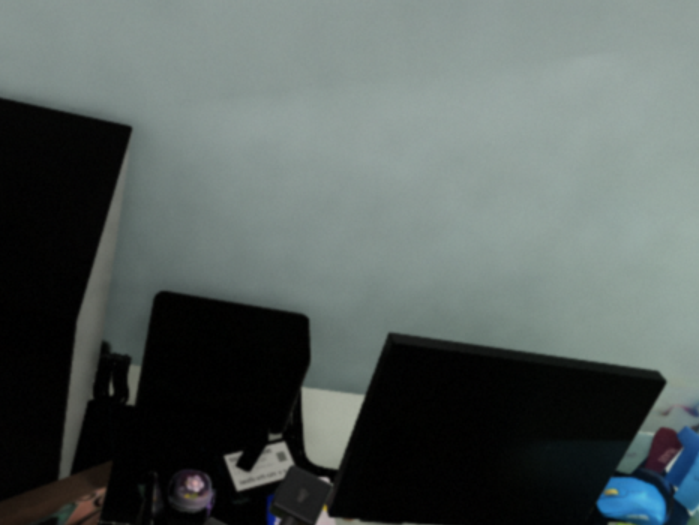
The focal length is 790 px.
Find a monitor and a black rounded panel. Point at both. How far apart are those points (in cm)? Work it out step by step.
Monitor: pixel (524, 416), depth ~ 87.4 cm
Black rounded panel: pixel (252, 365), depth ~ 96.8 cm
Difference in the image plane ~ 31.4 cm
Depth difference = 96.8 - 87.4 = 9.4 cm
Total distance = sqrt(difference in the image plane**2 + depth difference**2) = sqrt(31.4**2 + 9.4**2) = 32.8 cm
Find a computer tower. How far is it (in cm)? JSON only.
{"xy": [5, 297], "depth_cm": 61.7}
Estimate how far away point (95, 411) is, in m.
0.978
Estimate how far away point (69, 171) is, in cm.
76.5
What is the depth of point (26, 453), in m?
0.717
